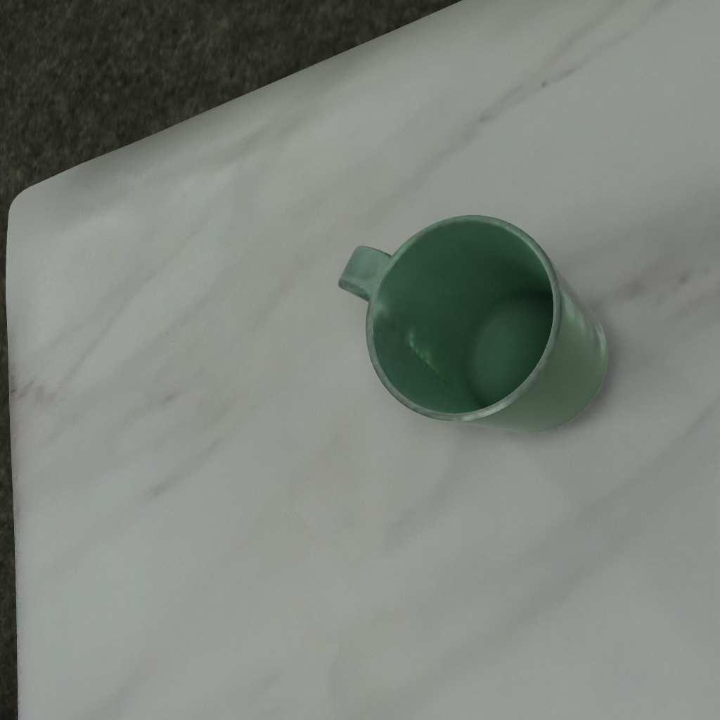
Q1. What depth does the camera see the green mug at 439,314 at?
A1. 15.8in.

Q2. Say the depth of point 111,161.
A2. 25.3in.

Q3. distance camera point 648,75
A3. 16.6in.

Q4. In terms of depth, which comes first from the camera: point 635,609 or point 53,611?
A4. Point 635,609.

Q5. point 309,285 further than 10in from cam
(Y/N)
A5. Y.

